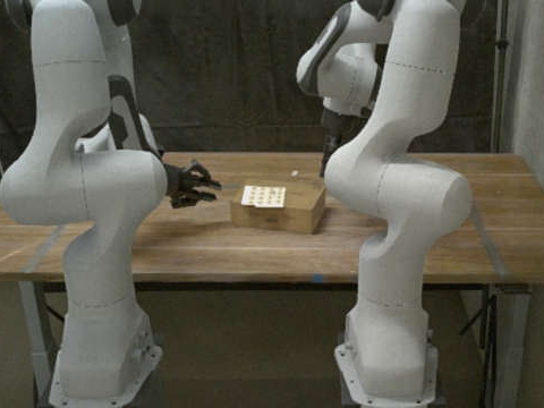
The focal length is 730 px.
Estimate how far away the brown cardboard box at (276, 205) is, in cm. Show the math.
Real size ≈ 23.8 cm
Edge pixels: (230, 200), (323, 211)
Apparent size = √((323 − 230)² + (211 − 200)²) = 94 px
Distance = focal length × real size ÷ apparent size = 730 × 23.8 ÷ 94 = 184.8 cm
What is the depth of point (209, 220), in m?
1.83
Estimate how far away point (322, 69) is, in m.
1.49
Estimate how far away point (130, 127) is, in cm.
141.9
